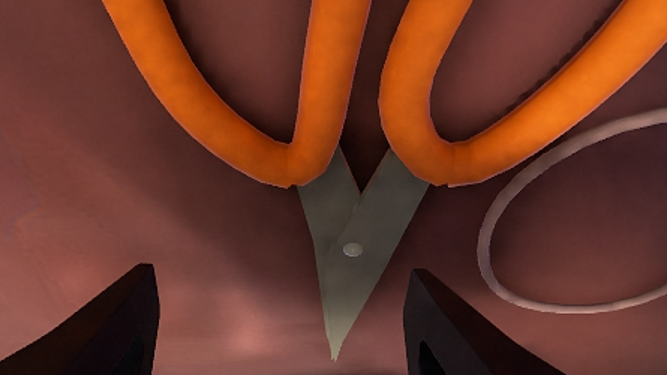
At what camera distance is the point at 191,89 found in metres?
0.097

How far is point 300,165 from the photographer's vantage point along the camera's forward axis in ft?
0.368

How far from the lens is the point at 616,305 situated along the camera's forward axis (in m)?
0.176

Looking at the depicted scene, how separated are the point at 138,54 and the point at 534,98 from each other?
0.232 feet

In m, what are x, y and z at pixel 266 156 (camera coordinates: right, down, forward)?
(-0.014, -0.006, 0.111)

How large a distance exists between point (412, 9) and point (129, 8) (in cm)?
4.3

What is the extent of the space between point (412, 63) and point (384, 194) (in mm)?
39

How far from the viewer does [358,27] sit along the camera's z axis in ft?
0.291

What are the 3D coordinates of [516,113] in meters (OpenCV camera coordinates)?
(0.034, -0.014, 0.110)

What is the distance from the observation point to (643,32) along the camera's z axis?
0.300ft

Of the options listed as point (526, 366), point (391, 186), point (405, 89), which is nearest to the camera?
point (526, 366)

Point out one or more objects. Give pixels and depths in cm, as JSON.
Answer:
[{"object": "orange handled scissors", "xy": [318, 161], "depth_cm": 11.0}]

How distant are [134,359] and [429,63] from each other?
0.075 meters

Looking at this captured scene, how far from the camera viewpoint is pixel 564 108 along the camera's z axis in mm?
103

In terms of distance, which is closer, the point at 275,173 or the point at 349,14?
the point at 349,14

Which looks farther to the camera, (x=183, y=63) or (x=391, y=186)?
(x=391, y=186)

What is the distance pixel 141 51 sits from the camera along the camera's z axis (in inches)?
3.50

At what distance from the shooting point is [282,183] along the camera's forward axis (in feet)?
0.379
